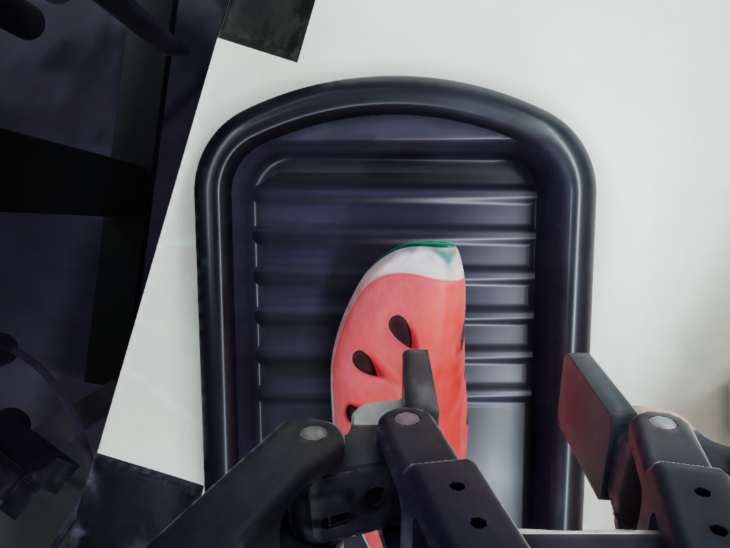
What is the depth value of the surface at (32,32)? Use a full sentence.
In camera coordinates, the surface at (32,32) has a depth of 37.2 cm.
What is the depth value of the surface at (139,409)? Use a full sentence.
In camera coordinates, the surface at (139,409) has a depth of 27.4 cm.
What is the depth value of the surface at (152,342)? Use a full sentence.
In camera coordinates, the surface at (152,342) has a depth of 27.1 cm.
Where does the surface at (32,32) sit, left or right, with respect to the gripper? Use a full sentence.
In this image, the surface at (32,32) sits on the gripper's left.
How far is the surface at (139,409) laterally from where the fingertips are? Use a full sentence.
The side offset from the fingertips to the surface at (139,409) works out to 13.9 cm left.
wrist view, fingers at the surface at (139,409), up or down? Use a full sentence.
To face the surface at (139,409) head-on, the arm should shift in its camera frame down.
In this wrist-cam shot, should you move up or down to point straight at the surface at (32,32)? Use a full sentence.
Judging by the wrist camera, the tool tip reaches alignment with the surface at (32,32) by moving up.
